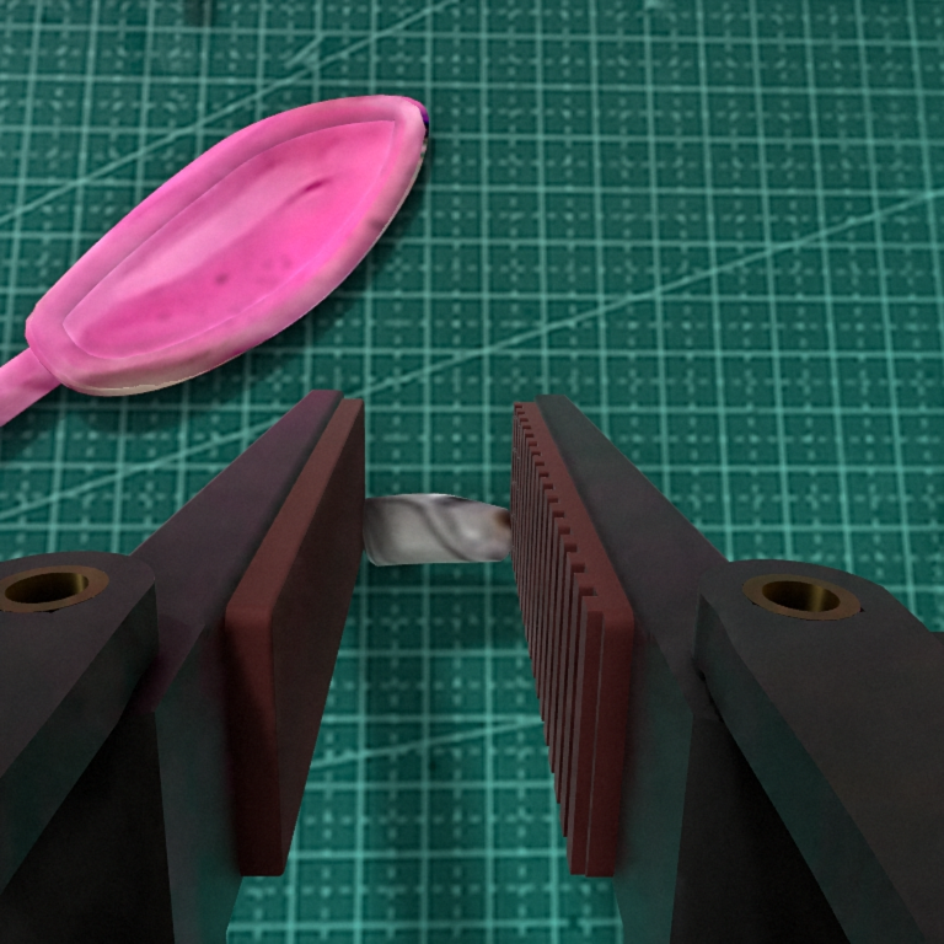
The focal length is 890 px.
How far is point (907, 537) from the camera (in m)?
0.148
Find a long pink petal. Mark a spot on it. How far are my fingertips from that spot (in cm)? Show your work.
Where the fingertips would meet: at (437, 476), depth ≈ 12.5 cm
Long pink petal: at (200, 301), depth ≈ 14.4 cm
Forward = object depth − fingertip depth = 14.4 − 12.5 = 1.9 cm
Right of the fingertips ≈ -3.9 cm
Down from the fingertips ≈ -2.8 cm
Straight-line distance = √(forward² + right² + down²) = √(1.9² + (-3.9)² + (-2.8)²) = 5.2 cm
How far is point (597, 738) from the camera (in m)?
0.061
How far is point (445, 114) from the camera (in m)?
0.159
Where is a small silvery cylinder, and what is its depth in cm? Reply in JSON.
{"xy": [472, 532], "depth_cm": 12.5}
